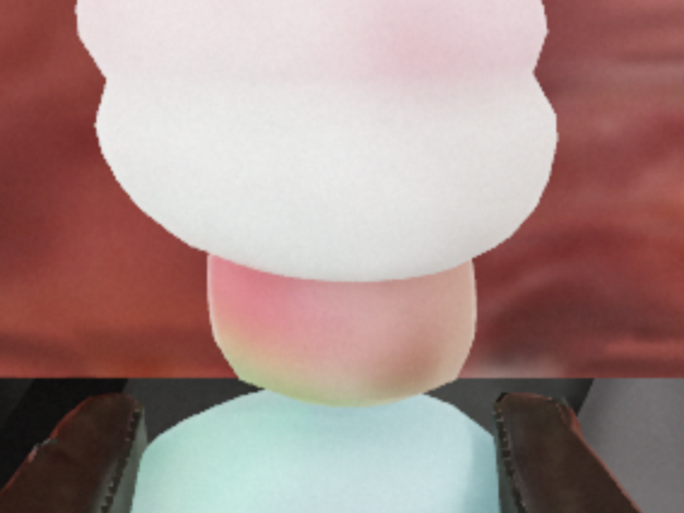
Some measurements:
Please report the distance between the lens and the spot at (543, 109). 3.5 in
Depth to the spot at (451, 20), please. 3.1 in
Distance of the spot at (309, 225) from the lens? 3.1 in
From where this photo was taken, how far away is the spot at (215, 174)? 3.1 in
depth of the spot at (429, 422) 3.8 in
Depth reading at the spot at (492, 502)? 3.6 in
